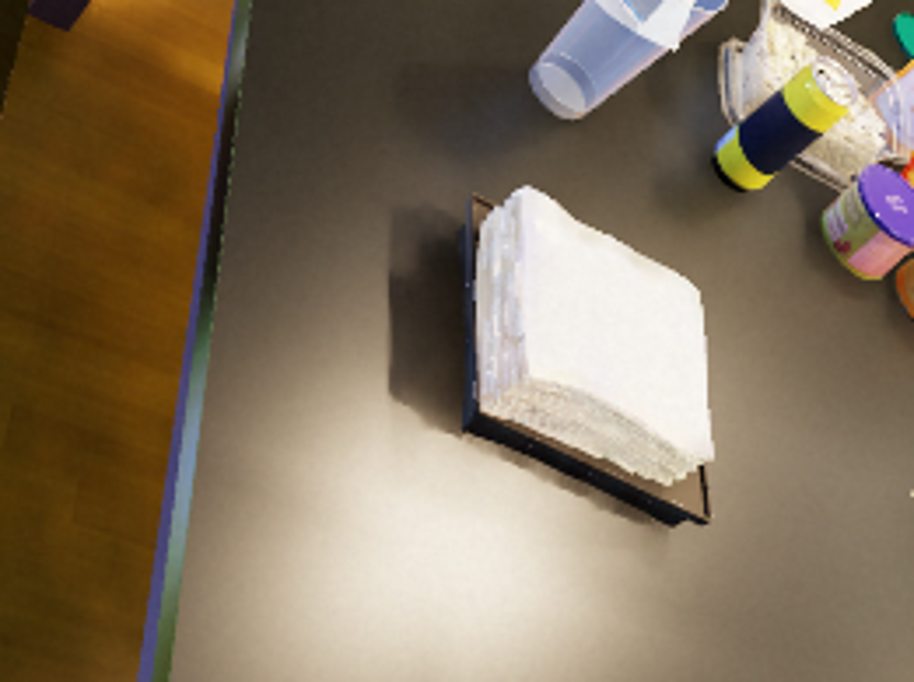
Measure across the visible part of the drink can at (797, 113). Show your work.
Physical size ≈ 14.9 cm
Opposite edges: (721, 179), (847, 71)
Apparent size = √((847 − 721)² + (179 − 71)²) = 166 px
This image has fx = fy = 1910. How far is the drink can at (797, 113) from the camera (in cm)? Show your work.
Depth = focal length × physical size / apparent size = 1910 × 14.9 / 166 = 171.4 cm
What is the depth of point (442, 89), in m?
1.58
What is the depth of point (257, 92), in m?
1.44
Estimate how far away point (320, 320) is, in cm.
134.3
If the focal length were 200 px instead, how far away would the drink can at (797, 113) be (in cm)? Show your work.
Depth = focal length × physical size / apparent size = 200 × 14.9 / 166 = 18.0 cm
